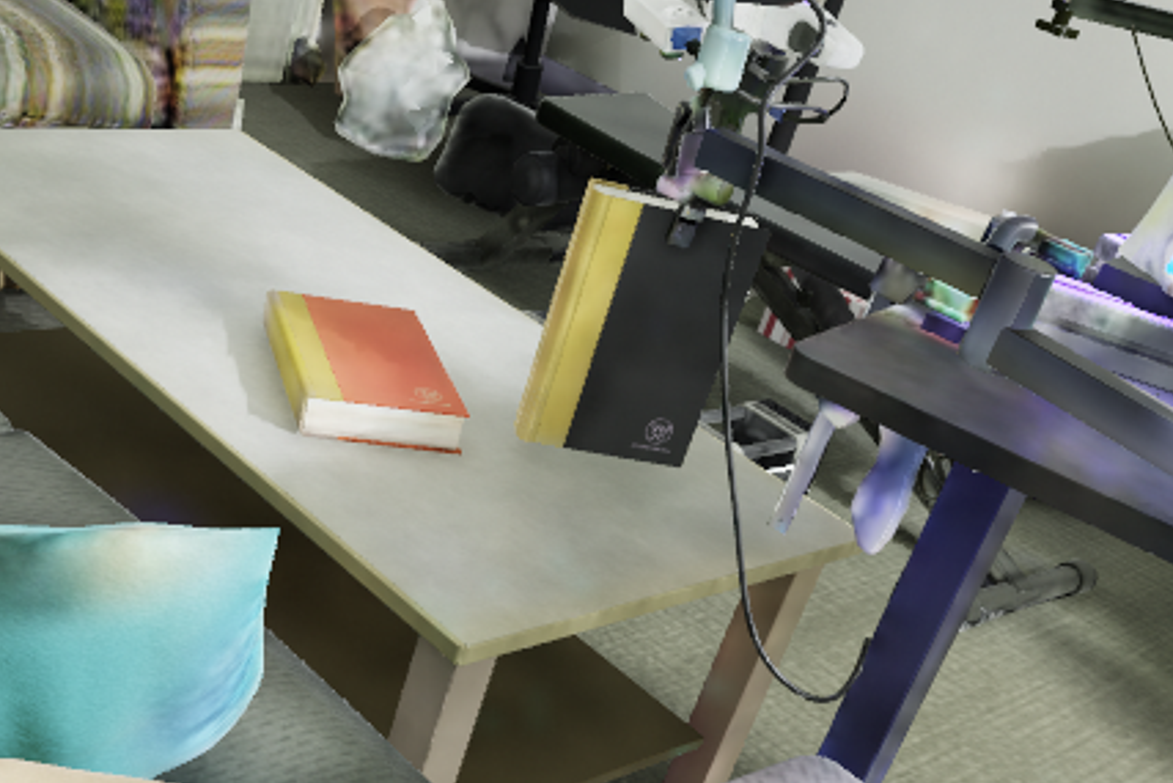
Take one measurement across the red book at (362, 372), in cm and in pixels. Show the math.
True span ≈ 17.6 cm
Edge pixels: (274, 360), (453, 386)
Span in the image = √((453 − 274)² + (386 − 360)²) = 181 px
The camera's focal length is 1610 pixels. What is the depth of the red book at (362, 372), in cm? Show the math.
Depth = focal length × true span ÷ span in the image = 1610 × 17.6 ÷ 181 = 156.6 cm
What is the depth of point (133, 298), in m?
1.657
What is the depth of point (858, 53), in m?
1.314
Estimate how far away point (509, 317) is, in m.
1.861
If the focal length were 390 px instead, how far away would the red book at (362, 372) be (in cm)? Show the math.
Depth = focal length × true span ÷ span in the image = 390 × 17.6 ÷ 181 = 37.9 cm
